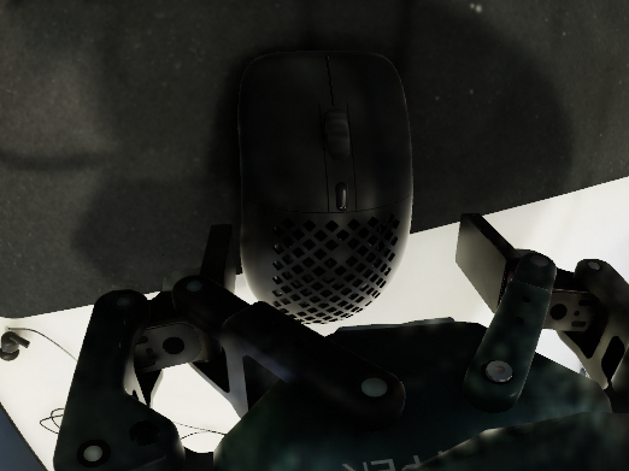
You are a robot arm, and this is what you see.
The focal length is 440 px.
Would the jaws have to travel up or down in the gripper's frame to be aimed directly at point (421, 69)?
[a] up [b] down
[a] up
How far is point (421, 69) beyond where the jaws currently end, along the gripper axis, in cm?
1.0 cm
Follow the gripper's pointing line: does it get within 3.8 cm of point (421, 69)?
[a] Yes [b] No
[b] No
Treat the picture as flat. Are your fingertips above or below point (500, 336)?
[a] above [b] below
[a] above
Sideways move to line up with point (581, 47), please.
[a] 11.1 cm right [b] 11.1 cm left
[a] 11.1 cm right
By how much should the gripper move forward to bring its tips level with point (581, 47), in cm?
1.2 cm
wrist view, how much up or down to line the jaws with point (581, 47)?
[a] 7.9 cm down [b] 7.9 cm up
[b] 7.9 cm up
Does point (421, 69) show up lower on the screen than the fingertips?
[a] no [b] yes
[a] no
